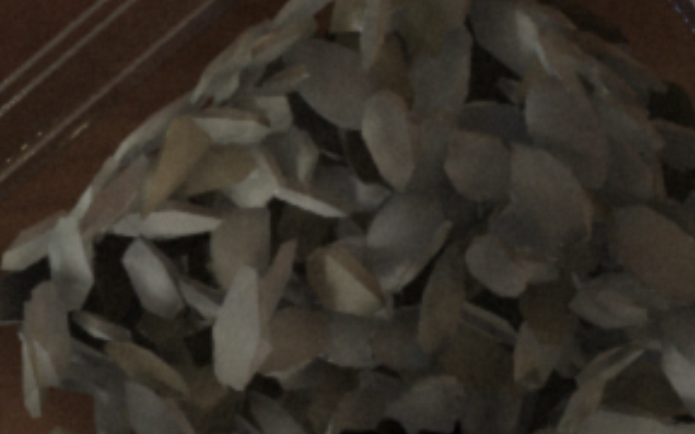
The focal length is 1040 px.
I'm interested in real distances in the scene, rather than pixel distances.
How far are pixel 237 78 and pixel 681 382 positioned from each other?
83mm

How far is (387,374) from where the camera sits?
0.612 feet

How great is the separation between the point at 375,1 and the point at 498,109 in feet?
0.092

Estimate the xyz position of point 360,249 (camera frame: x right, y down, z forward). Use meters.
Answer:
(0.002, 0.005, 0.167)

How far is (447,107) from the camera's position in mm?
156

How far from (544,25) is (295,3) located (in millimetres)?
38

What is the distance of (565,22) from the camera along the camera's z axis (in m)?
0.155

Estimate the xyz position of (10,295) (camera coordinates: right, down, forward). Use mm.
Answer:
(-53, 12, 172)

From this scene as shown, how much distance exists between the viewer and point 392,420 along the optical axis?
0.168 meters

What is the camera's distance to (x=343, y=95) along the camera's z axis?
0.511ft

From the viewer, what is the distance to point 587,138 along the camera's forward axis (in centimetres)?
14.7

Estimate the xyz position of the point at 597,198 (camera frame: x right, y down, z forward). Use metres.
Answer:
(0.037, -0.003, 0.155)

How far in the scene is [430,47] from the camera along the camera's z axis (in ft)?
0.523

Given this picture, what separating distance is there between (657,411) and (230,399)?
68 mm

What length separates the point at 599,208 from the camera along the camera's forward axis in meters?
0.153

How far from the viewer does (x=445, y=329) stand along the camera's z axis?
16.5 cm
